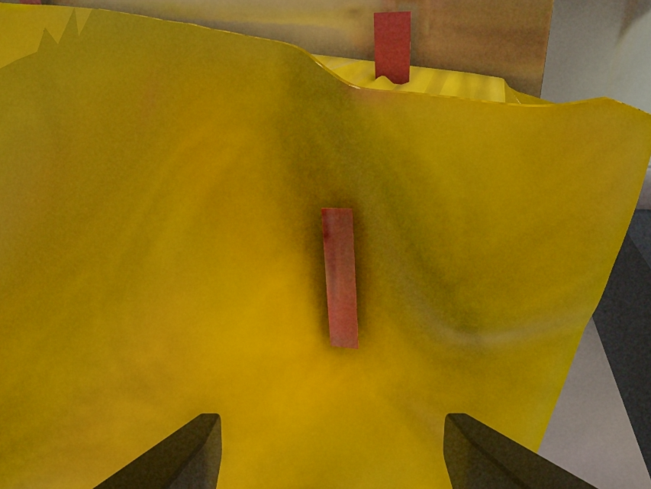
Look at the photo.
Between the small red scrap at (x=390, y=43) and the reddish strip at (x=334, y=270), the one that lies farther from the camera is the reddish strip.
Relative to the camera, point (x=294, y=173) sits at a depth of 15.1 centimetres.
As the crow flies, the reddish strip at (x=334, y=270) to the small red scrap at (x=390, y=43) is 6.9 centimetres.
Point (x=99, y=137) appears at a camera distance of 13.6 centimetres.
